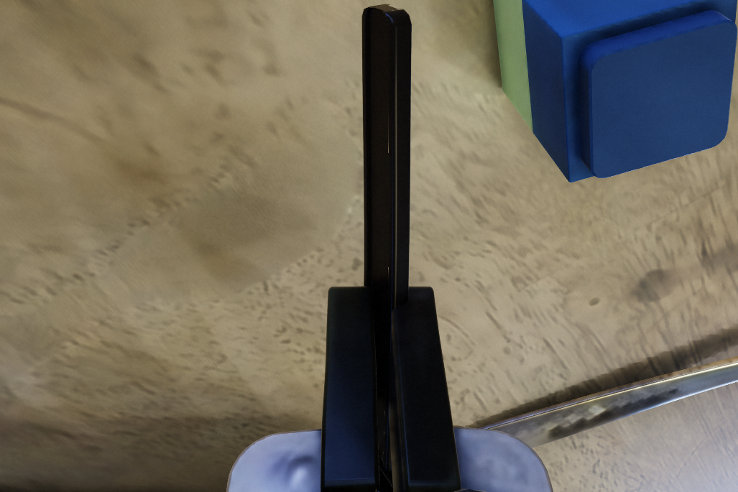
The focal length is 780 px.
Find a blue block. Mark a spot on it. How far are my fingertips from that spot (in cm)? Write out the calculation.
Where the fingertips would meet: pixel (379, 328), depth ~ 13.1 cm
Blue block: pixel (670, 24), depth ~ 13.5 cm
Ahead = object depth - fingertip depth = 13.5 - 13.1 = 0.4 cm
Right of the fingertips ~ 5.0 cm
Down from the fingertips ~ -5.2 cm
Distance = sqrt(ahead**2 + right**2 + down**2) = sqrt(0.4**2 + 5.0**2 + (-5.2)**2) = 7.2 cm
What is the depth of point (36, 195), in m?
0.175
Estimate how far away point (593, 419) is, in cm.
25.3
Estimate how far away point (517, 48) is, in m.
0.161
